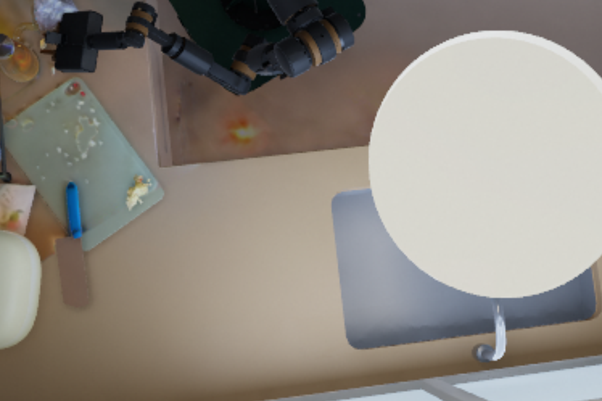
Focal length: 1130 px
The physical width of the pale green cutting board seen at <97, 160> comes out to 23 cm.
A ruler laid along the pale green cutting board seen at <97, 160> would read about 36 cm.
The estimated depth of the pale green cutting board seen at <97, 160> from the camera is 272 cm.
